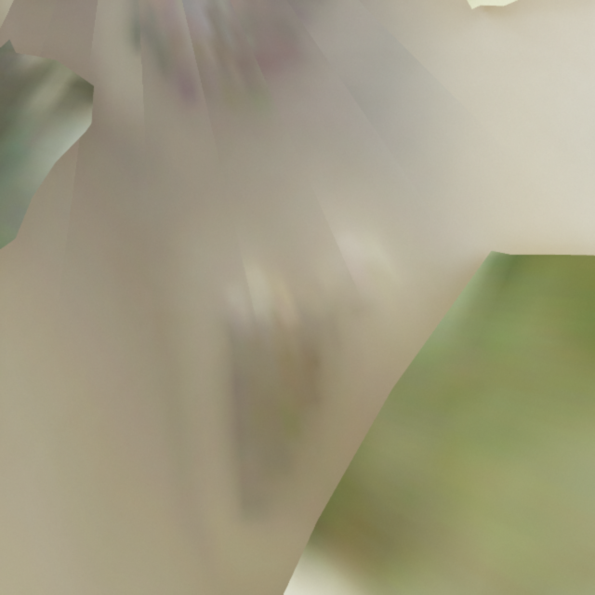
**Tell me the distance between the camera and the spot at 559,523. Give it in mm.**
18 millimeters

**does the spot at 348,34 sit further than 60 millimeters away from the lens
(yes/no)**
No

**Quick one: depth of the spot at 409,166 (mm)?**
28 millimeters

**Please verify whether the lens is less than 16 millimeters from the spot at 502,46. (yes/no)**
No

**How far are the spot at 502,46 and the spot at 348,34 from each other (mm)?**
9 millimeters

